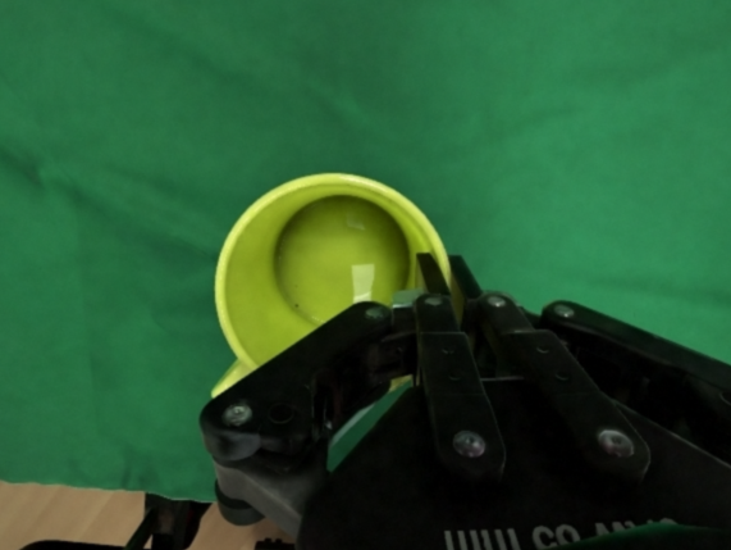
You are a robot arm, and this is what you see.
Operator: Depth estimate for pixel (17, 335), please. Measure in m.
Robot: Roughly 0.281 m.
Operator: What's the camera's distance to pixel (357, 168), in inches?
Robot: The depth is 10.4 in.
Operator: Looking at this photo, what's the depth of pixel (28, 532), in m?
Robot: That's 1.137 m.
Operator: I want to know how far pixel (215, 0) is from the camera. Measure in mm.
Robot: Close to 247 mm.
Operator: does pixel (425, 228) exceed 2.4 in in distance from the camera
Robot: Yes
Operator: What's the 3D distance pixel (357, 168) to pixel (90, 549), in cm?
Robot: Looks like 33.2 cm.
